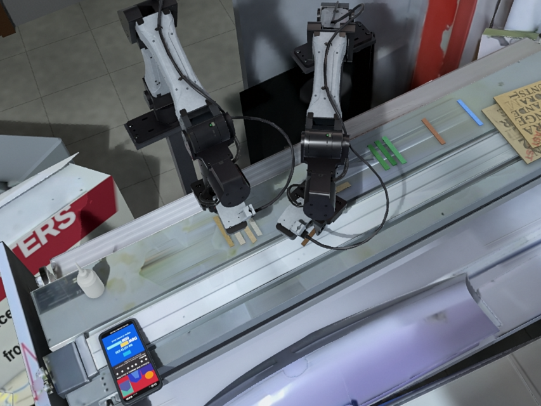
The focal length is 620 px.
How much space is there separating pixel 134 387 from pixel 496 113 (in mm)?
997

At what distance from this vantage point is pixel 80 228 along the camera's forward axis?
6.481ft

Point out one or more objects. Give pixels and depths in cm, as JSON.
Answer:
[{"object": "white glue bottle", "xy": [92, 280], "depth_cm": 120.3}, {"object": "black smartphone", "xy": [134, 355], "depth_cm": 116.0}, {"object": "whitish plastic sheet", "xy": [358, 375], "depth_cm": 119.0}]

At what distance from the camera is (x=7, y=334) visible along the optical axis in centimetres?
202.0

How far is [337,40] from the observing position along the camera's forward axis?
1147 millimetres

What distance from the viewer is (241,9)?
76.48 inches

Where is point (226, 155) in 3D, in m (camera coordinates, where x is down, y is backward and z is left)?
(-0.082, -1.064, 0.077)

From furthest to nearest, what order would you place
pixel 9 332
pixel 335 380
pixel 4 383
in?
pixel 4 383
pixel 9 332
pixel 335 380

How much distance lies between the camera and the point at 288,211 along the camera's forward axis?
3.925 ft

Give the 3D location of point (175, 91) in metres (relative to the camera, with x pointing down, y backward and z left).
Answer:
(-0.188, -1.035, 0.160)

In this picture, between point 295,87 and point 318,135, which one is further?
point 295,87

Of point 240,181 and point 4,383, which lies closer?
point 240,181

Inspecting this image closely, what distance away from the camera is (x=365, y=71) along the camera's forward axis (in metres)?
2.378

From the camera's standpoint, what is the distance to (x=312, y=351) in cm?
122.6

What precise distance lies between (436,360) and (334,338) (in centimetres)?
20.1

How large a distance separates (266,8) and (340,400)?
1.288 m

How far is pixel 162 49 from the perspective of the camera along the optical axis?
1.038m

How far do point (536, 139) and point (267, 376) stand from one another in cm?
79.0
